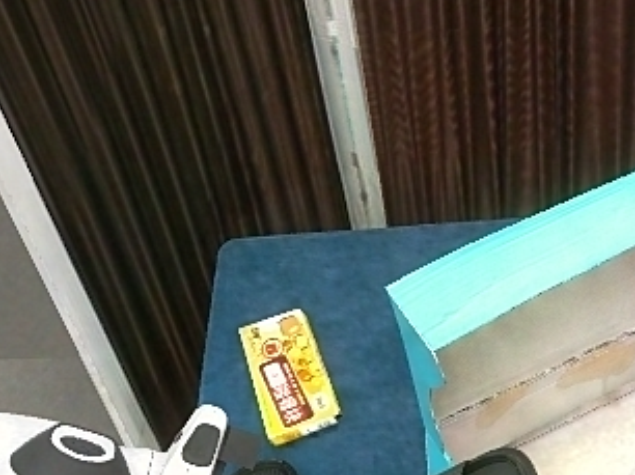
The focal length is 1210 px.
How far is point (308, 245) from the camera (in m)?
1.491
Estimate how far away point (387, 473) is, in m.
1.258
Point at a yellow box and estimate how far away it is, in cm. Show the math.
Position in the image: (295, 401)
Edges: (255, 388), (323, 365)
Apparent size = sqrt((323 - 255)^2 + (388 - 365)^2) = 72 px
Physical size: about 7.9 cm
Distance = focal length * physical size / apparent size = 1210 * 7.9 / 72 = 132.8 cm
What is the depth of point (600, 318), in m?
1.201
